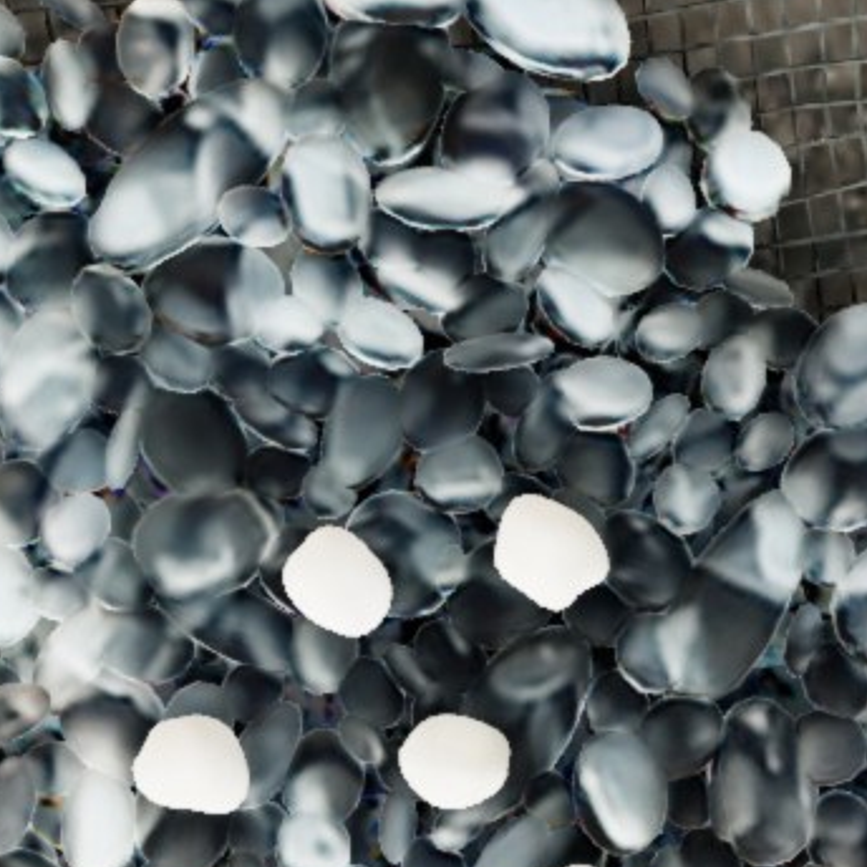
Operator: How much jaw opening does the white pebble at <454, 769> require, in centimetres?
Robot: About 2.3 centimetres.
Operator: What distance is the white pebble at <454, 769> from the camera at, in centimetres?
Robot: Roughly 33.4 centimetres.
